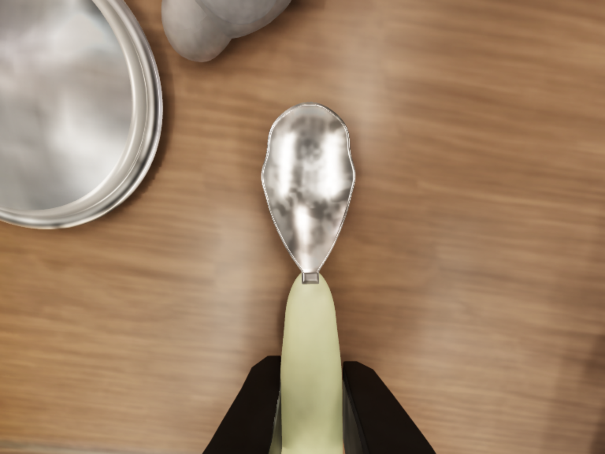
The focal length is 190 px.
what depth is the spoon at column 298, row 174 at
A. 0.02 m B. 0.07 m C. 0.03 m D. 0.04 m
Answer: B
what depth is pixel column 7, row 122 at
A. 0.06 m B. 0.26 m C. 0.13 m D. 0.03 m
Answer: A
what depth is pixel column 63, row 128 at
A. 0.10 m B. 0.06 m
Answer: B
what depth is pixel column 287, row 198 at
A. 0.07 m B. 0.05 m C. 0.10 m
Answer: A
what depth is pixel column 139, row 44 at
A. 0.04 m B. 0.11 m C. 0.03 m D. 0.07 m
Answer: D
